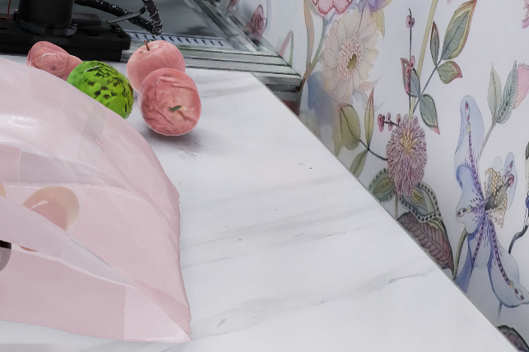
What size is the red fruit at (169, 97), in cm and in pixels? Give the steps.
Real span ≈ 7.1 cm
Endpoints: (169, 68), (169, 135)
Span in pixels = 135 - 68 = 67 px
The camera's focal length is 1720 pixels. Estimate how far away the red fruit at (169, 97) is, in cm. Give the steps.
Depth = focal length × real span / span in pixels = 1720 × 7.1 / 67 = 182.3 cm
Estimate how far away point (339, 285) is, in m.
1.563
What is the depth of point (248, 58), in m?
2.104
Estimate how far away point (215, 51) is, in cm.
211.0
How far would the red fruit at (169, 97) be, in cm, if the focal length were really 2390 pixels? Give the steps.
Depth = focal length × real span / span in pixels = 2390 × 7.1 / 67 = 253.3 cm
